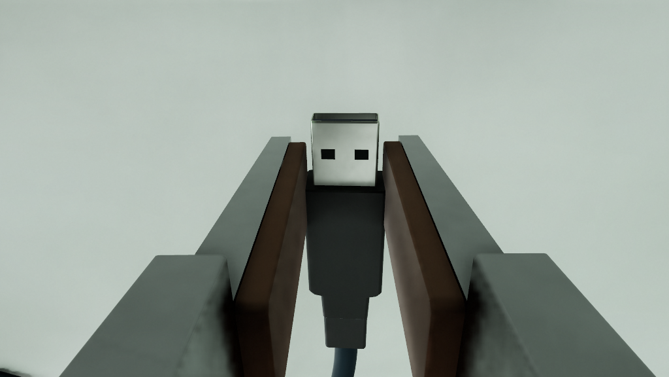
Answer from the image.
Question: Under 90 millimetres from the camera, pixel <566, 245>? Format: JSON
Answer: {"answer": false}

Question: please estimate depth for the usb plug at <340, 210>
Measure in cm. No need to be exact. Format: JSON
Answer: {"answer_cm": 8}

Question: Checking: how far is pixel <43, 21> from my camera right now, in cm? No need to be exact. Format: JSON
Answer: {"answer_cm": 13}

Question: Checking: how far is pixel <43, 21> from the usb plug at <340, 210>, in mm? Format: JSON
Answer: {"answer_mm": 121}

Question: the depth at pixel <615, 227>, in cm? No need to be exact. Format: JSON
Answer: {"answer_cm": 17}

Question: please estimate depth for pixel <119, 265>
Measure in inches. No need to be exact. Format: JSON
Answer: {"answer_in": 8}

